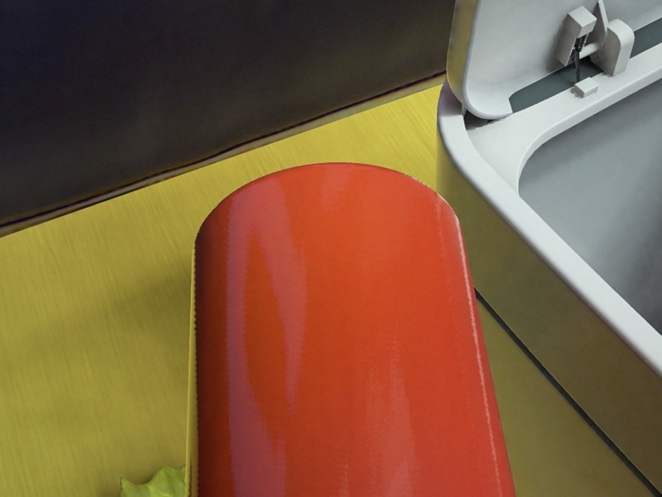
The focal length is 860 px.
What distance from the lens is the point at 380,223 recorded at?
0.578 feet

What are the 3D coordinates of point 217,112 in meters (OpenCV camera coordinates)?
(-0.079, -0.095, 0.602)

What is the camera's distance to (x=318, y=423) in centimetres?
14.9

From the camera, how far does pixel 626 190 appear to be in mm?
422

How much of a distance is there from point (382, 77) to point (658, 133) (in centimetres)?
31.0

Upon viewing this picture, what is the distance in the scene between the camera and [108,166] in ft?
2.010

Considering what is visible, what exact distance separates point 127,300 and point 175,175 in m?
0.123

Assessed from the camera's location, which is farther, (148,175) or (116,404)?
(148,175)

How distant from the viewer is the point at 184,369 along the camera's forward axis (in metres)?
0.551

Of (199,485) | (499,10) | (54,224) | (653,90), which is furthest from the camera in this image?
(54,224)

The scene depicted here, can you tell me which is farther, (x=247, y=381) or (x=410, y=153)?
(x=410, y=153)

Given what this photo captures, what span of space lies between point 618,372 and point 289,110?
1.528 feet

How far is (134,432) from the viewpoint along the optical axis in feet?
1.726

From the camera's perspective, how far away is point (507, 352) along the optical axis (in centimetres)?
28.4

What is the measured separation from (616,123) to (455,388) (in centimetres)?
24.8

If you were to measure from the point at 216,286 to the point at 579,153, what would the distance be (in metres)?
0.239

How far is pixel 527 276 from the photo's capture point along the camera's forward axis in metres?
0.245

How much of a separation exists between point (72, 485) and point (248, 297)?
1.271ft

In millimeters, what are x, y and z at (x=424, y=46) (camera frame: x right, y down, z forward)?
(70, -153, 654)

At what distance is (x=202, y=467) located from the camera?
15.9cm

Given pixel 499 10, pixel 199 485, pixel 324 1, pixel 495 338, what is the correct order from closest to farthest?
pixel 199 485
pixel 499 10
pixel 495 338
pixel 324 1

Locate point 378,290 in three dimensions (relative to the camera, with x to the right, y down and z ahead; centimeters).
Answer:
(0.9, 0.8, 16.6)

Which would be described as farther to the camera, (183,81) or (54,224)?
(54,224)
